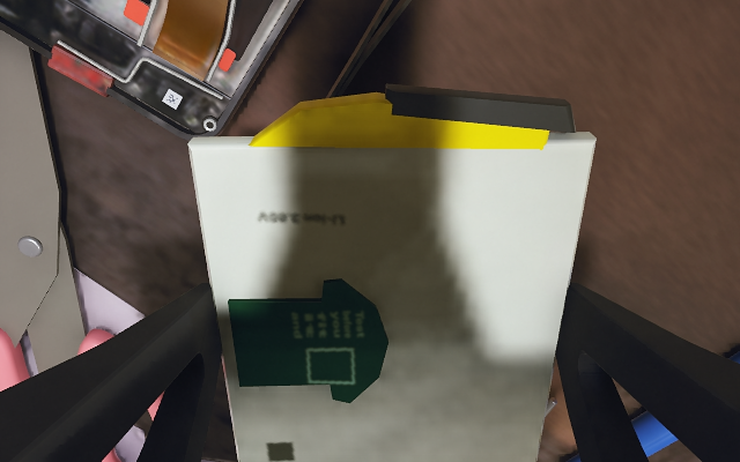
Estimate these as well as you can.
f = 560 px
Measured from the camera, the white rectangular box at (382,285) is 10.8 cm away.
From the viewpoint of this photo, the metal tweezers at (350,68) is 13.9 cm away.
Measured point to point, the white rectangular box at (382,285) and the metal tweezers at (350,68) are 6.0 cm apart.
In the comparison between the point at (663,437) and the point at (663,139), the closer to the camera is the point at (663,139).
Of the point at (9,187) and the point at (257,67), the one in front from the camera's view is the point at (257,67).
